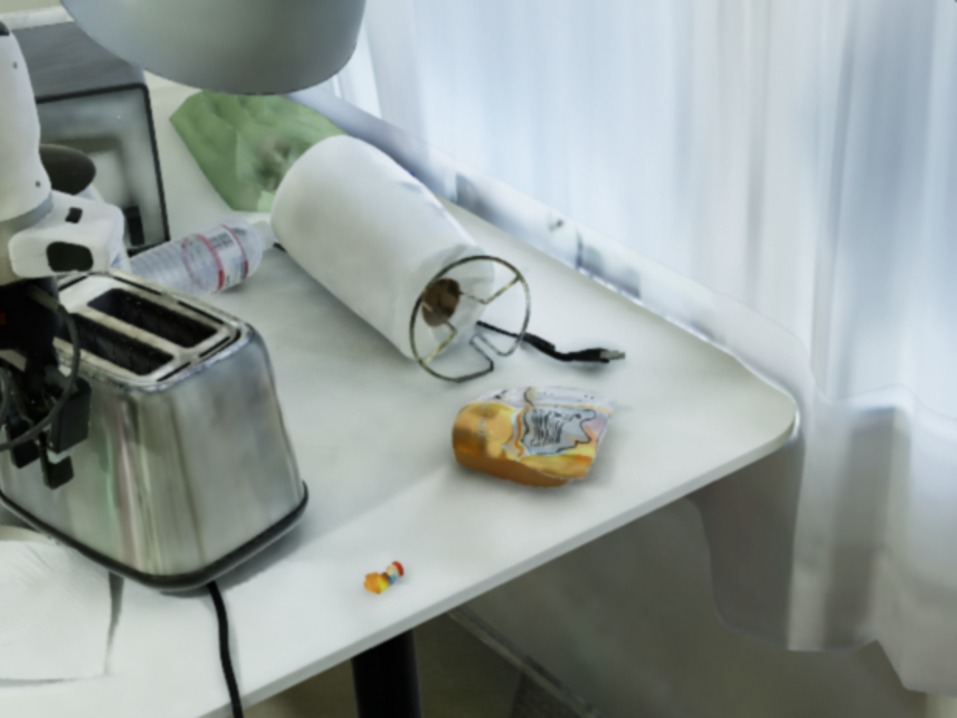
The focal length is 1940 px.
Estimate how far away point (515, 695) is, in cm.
256.7
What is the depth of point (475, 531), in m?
1.603
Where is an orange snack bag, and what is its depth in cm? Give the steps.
Position in the image: (518, 430)
Edges: (454, 420), (600, 444)
Size in pixels = √((600 − 454)² + (444 − 420)²) = 148 px
Actual size ≈ 12.8 cm
Depth = focal length × actual size ÷ size in pixels = 1940 × 12.8 ÷ 148 = 167.8 cm
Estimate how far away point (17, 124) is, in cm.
126.7
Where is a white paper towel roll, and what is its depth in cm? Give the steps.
Position in the image: (328, 231)
Edges: (329, 291), (421, 183)
Size in pixels = √((421 − 329)² + (291 − 183)²) = 142 px
Actual size ≈ 14.0 cm
Depth = focal length × actual size ÷ size in pixels = 1940 × 14.0 ÷ 142 = 191.3 cm
